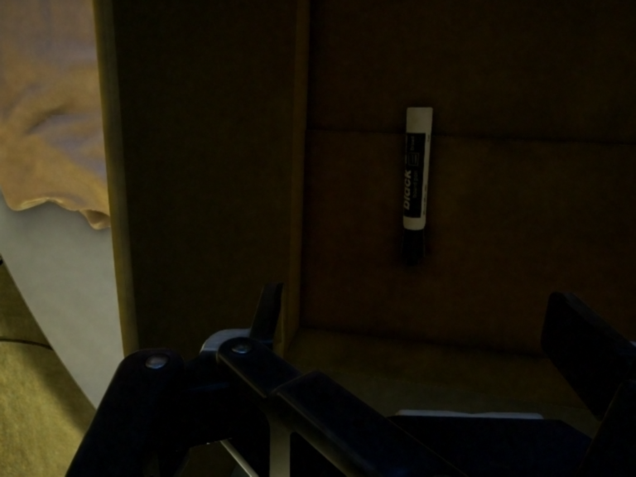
Q1. If I wanted my jaws lined up with the marker at (x=418, y=158), how far would I slide sideways?
A1. 40 mm to the right.

Q2. How far should the end effector advance along its axis to be level with the marker at (x=418, y=158)?
A2. Approximately 200 mm.

Q3. What lateral correction lines the TCP up with point (x=479, y=189)?
A3. 89 mm to the right.

